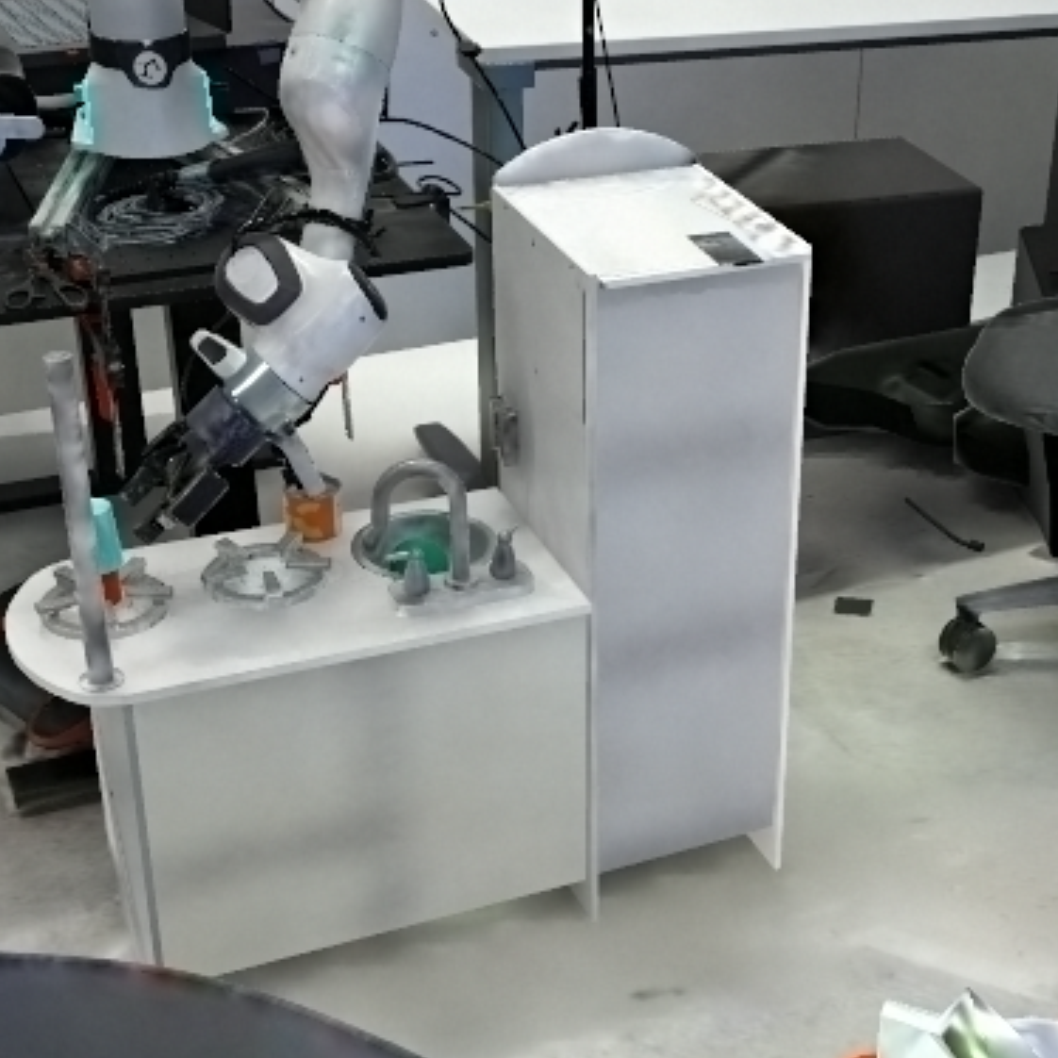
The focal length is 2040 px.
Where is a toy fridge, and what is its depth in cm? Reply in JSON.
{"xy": [615, 151], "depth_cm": 233.0}
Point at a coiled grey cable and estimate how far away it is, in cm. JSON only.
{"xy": [202, 219], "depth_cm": 241.6}
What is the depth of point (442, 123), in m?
3.765
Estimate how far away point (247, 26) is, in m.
2.898
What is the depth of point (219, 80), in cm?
279.8
